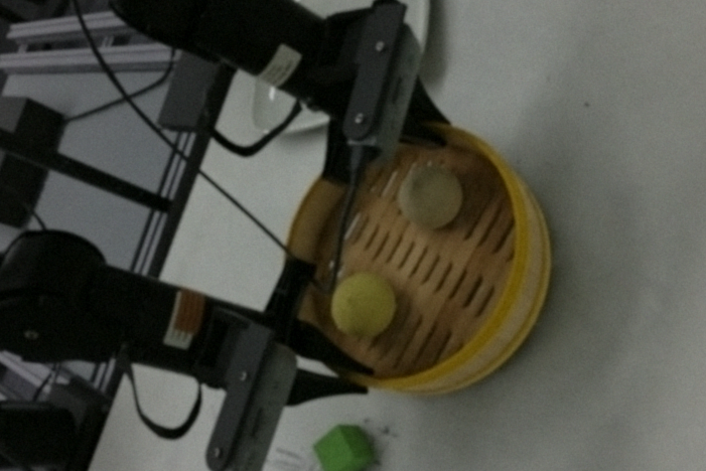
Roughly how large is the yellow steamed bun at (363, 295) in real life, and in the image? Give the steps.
Physical size: about 5.2 cm
Endpoints: (363, 273), (363, 337)
Size in pixels = 337 - 273 = 64 px
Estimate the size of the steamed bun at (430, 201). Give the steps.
Physical size: about 5.1 cm
Endpoints: (430, 165), (430, 228)
Size in pixels = 228 - 165 = 63 px
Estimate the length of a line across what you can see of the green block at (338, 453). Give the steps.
Physical size: about 4.6 cm
Endpoints: (320, 463), (366, 439)
Size in pixels = sqrt((366 - 320)^2 + (463 - 439)^2) = 52 px
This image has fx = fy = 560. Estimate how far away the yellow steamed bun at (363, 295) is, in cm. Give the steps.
Depth = focal length * physical size / size in pixels = 560 * 5.2 / 64 = 45.5 cm
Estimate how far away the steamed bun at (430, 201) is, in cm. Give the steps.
Depth = focal length * physical size / size in pixels = 560 * 5.1 / 63 = 45.3 cm
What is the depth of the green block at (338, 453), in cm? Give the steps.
Depth = focal length * physical size / size in pixels = 560 * 4.6 / 52 = 49.5 cm
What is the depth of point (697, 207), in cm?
40.5
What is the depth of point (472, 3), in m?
0.56
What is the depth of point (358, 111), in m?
0.33
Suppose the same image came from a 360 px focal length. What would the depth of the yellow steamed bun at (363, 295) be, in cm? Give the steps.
Depth = focal length * physical size / size in pixels = 360 * 5.2 / 64 = 29.2 cm
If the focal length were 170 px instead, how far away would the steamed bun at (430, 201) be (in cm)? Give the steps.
Depth = focal length * physical size / size in pixels = 170 * 5.1 / 63 = 13.8 cm
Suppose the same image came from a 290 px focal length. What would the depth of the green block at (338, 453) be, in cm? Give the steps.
Depth = focal length * physical size / size in pixels = 290 * 4.6 / 52 = 25.7 cm
